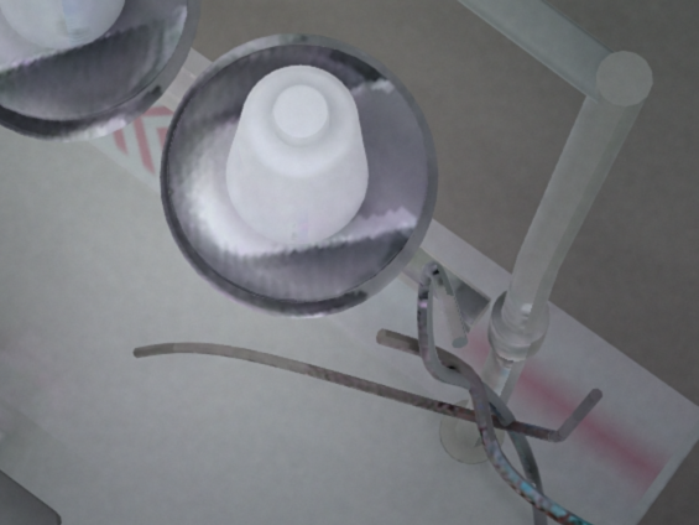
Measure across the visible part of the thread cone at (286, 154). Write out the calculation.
True span ≈ 5.6 cm
Opposite edges: (228, 154), (364, 154)
Span in pixels = 364 − 228 = 136 px
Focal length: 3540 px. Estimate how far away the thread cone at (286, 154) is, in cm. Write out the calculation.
Depth = focal length × true span / span in pixels = 3540 × 5.6 / 136 = 145.8 cm
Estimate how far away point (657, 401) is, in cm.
172.2
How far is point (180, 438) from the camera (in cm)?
171.9
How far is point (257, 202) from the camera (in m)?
1.380
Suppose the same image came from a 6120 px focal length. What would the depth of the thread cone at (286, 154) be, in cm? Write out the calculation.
Depth = focal length × true span / span in pixels = 6120 × 5.6 / 136 = 252.0 cm
